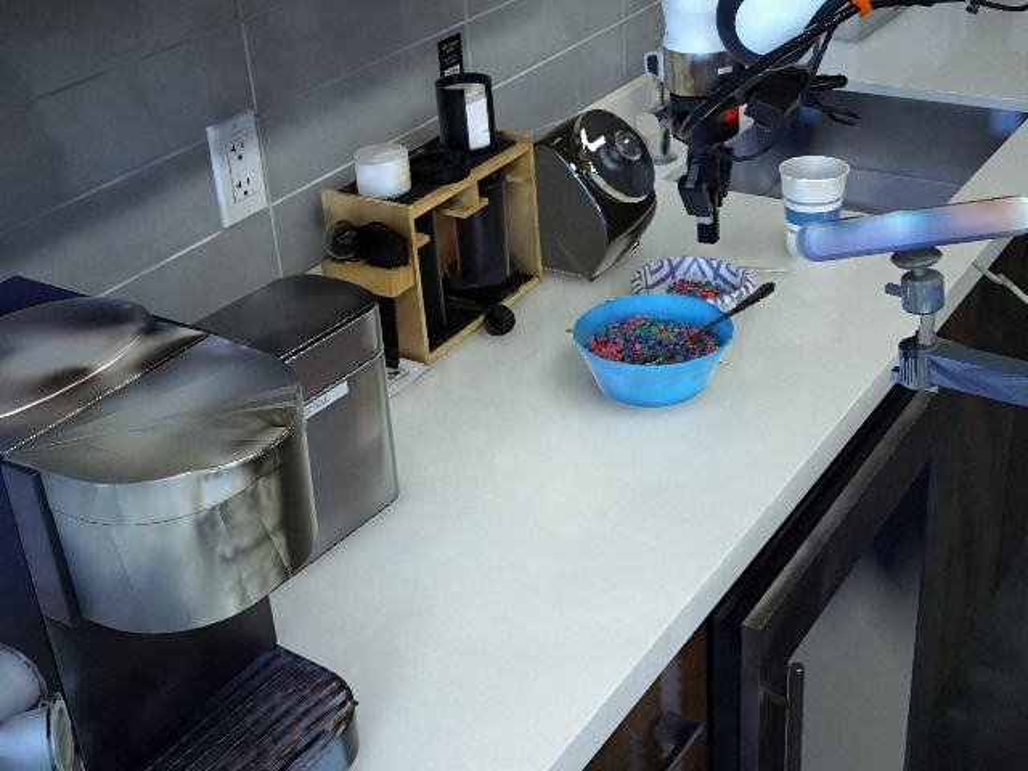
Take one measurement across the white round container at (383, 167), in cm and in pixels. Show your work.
Physical size: about 6.5 cm
Edge pixels: (379, 144), (385, 199)
Size in the image = sqrt((385 - 379)^2 + (199 - 144)^2) = 55 px
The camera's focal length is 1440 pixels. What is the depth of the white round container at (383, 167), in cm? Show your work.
Depth = focal length * physical size / size in the image = 1440 * 6.5 / 55 = 170.2 cm
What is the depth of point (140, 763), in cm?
106.9
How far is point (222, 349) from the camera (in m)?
1.023
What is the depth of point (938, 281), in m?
1.083
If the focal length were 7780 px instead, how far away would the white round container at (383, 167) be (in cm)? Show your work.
Depth = focal length * physical size / size in the image = 7780 * 6.5 / 55 = 919.5 cm
